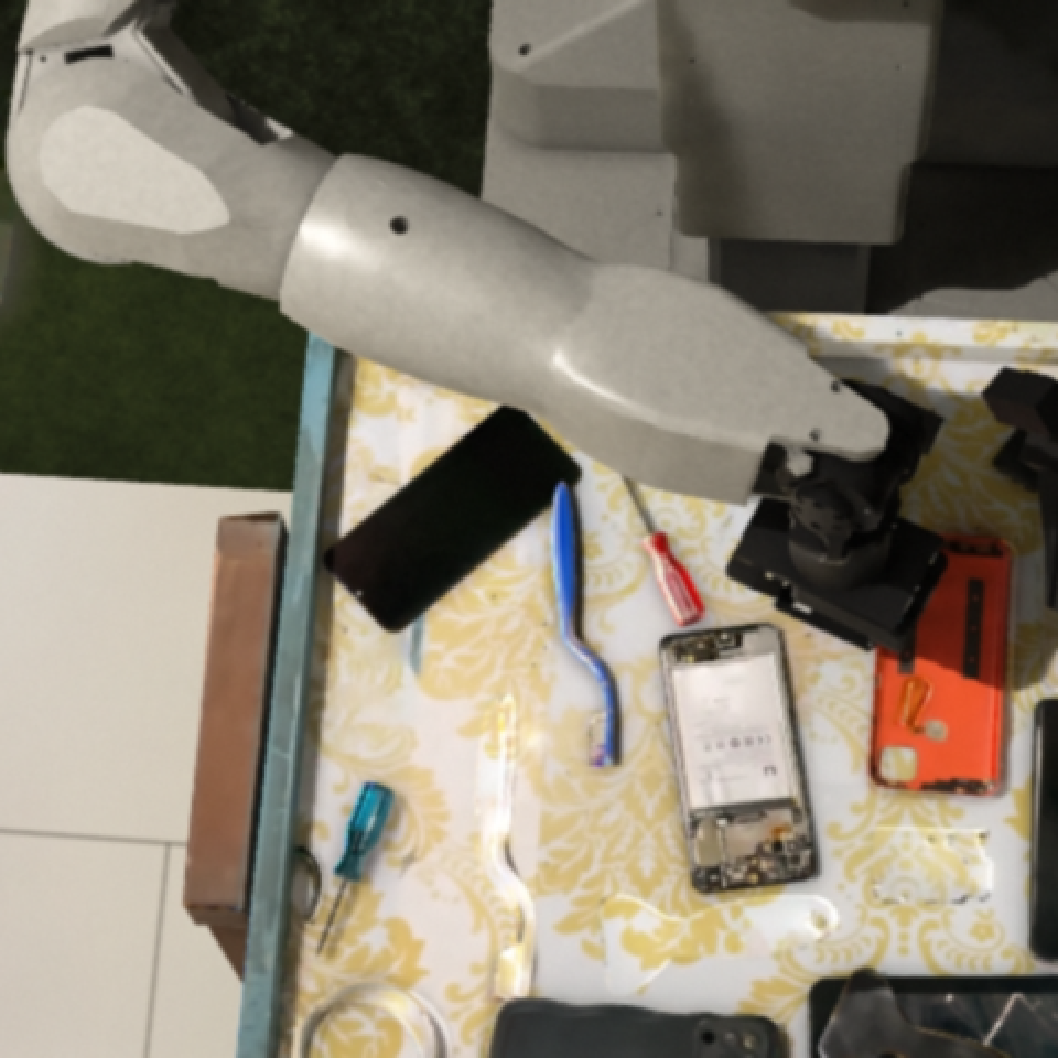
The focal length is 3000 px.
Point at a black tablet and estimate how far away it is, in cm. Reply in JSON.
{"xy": [1021, 1003], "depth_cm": 175.1}
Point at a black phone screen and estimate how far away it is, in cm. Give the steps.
Pixel: (424, 538)
Opposite edges: (355, 598), (549, 436)
Size in pixels = sqrt((549 - 355)^2 + (598 - 436)^2) = 253 px
Physical size ≈ 16.2 cm
Depth = focal length * physical size / size in pixels = 3000 * 16.2 / 253 = 192.1 cm
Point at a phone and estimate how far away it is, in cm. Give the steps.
Pixel: (730, 748)
Opposite edges: (674, 766), (797, 749)
Size in pixels = sqrt((797 - 674)^2 + (766 - 749)^2) = 124 px
Physical size ≈ 7.5 cm
Depth = focal length * physical size / size in pixels = 3000 * 7.5 / 124 = 181.5 cm
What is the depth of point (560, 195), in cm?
242.3
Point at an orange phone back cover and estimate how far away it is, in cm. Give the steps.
Pixel: (955, 671)
Opposite edges: (934, 790), (948, 533)
Size in pixels = sqrt((948 - 934)^2 + (790 - 533)^2) = 257 px
Physical size ≈ 16.6 cm
Depth = focal length * physical size / size in pixels = 3000 * 16.6 / 257 = 193.8 cm
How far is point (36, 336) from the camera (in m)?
2.660
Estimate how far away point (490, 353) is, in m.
1.596
